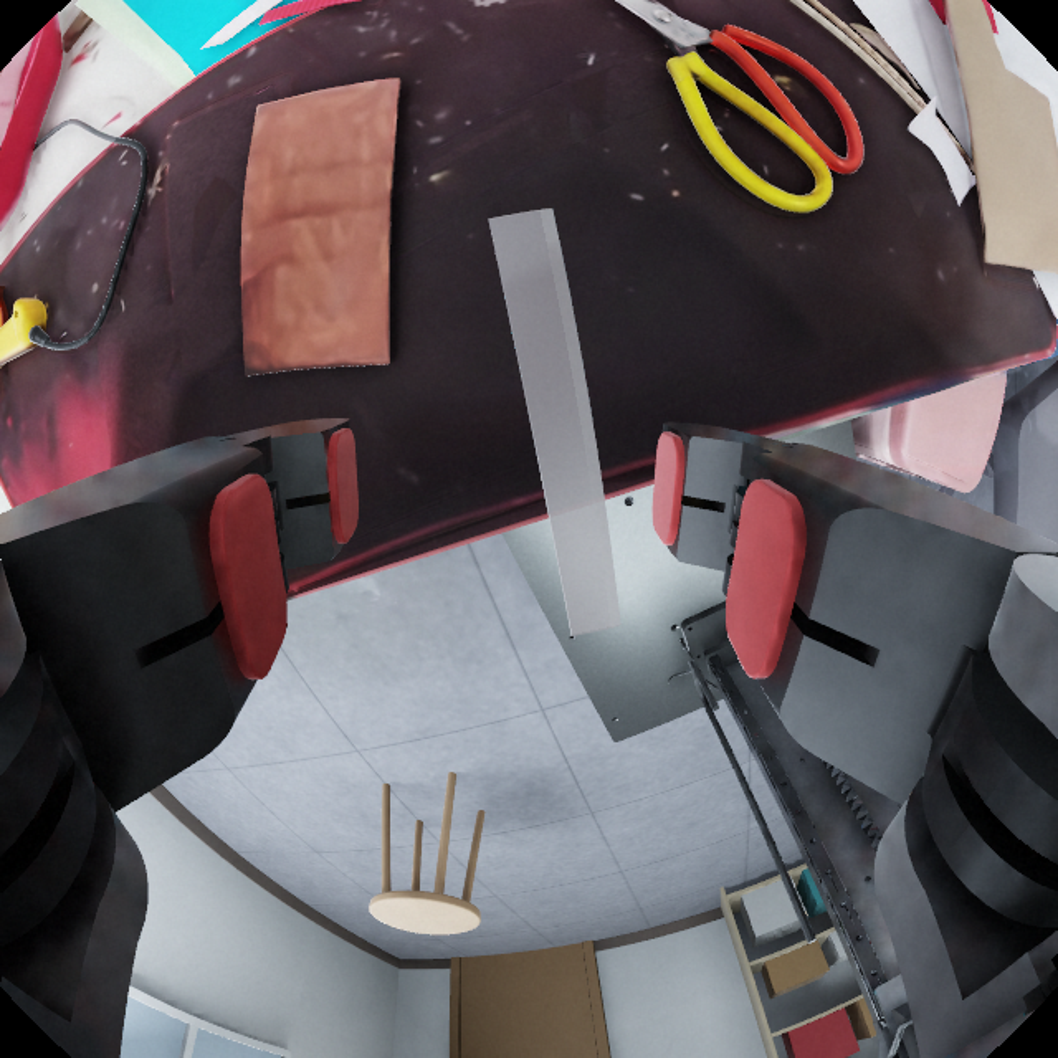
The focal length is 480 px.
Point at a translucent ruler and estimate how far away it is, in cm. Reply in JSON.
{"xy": [576, 552], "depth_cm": 23.6}
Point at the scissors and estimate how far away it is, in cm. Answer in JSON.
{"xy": [685, 61], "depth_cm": 13.9}
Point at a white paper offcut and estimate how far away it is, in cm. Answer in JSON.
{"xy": [959, 199], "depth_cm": 15.9}
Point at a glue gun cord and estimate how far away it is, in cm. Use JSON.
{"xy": [131, 225], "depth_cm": 15.3}
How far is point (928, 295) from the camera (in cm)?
18.6
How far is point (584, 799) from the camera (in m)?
1.474
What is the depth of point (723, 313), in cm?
19.5
